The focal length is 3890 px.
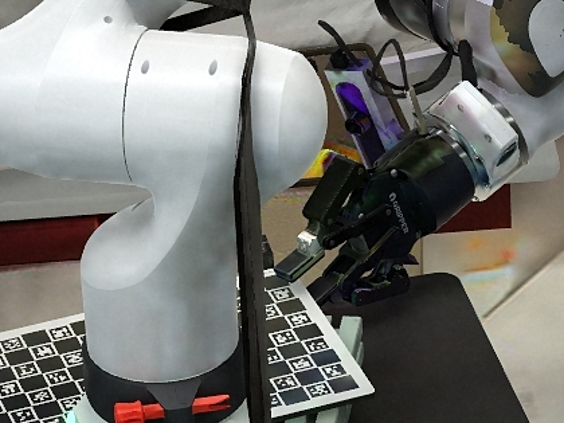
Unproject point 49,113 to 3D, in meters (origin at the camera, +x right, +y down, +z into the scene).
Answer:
(-0.160, -0.067, 2.671)

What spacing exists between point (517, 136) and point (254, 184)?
507 millimetres

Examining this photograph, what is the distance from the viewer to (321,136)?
8.787ft

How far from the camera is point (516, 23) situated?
3109mm

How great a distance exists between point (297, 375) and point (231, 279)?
269mm

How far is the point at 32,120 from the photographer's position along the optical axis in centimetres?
267.5

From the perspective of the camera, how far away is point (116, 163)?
2677 millimetres

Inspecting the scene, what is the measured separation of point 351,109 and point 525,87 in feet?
0.502

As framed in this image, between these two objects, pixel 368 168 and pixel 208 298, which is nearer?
pixel 208 298

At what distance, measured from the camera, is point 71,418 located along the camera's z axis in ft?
9.303

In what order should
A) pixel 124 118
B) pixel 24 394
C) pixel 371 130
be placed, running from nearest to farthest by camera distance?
pixel 124 118 → pixel 24 394 → pixel 371 130

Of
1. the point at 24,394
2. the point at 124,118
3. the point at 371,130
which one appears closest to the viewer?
the point at 124,118

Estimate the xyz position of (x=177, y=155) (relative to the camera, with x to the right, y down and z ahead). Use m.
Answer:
(-0.071, -0.039, 2.658)

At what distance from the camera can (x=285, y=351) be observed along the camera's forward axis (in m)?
3.041

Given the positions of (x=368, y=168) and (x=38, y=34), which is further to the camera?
(x=368, y=168)

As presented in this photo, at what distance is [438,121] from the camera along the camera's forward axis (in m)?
3.154

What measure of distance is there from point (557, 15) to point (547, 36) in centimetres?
1.9

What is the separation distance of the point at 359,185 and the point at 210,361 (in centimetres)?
37.6

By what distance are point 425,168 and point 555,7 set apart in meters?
0.166

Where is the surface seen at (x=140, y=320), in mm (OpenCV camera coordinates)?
(-100, 77, 2738)

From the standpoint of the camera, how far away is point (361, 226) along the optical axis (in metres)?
3.114

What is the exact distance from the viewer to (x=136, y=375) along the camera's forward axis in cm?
276.4

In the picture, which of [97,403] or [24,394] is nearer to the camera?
[97,403]
